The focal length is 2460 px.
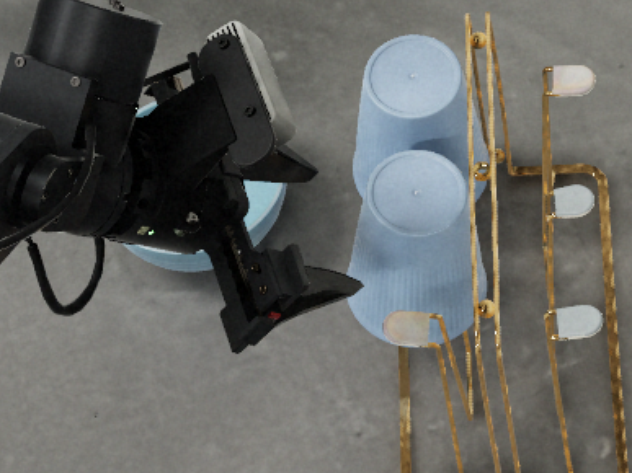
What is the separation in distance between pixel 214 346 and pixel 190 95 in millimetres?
311

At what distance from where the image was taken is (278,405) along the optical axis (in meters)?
1.479

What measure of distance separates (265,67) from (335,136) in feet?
1.161

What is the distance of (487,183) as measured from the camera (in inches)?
60.95

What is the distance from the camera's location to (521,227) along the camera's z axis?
1527 millimetres

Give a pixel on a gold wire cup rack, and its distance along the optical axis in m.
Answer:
[404, 325], 1.331 m

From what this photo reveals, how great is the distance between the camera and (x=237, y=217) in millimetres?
1247

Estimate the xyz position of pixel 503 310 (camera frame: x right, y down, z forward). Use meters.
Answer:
(0.114, 0.045, 1.496)

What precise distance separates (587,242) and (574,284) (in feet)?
0.104

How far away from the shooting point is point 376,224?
4.488 ft

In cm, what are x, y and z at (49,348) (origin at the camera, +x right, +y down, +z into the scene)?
(-16.4, 6.9, 151.9)

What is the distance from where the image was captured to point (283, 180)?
4.436 feet

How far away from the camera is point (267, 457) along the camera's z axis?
1.460m

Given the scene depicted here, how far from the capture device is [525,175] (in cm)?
154.4
